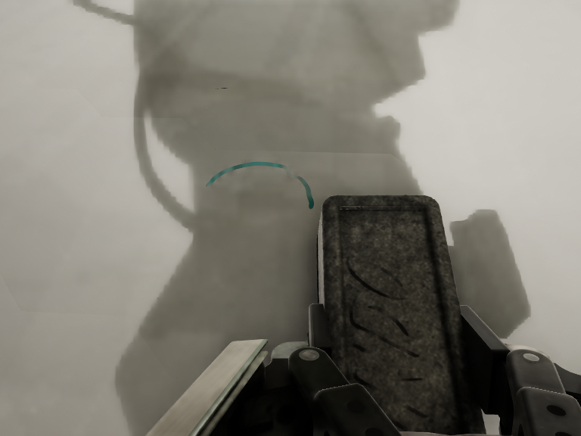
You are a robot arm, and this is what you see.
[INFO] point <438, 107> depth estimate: 251 millimetres
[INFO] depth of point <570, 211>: 209 millimetres
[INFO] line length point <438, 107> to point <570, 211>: 92 millimetres
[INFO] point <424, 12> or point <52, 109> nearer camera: Point <52, 109>
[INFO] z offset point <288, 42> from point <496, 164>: 63 millimetres
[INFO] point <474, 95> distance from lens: 256 millimetres
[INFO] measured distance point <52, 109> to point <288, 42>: 161 millimetres
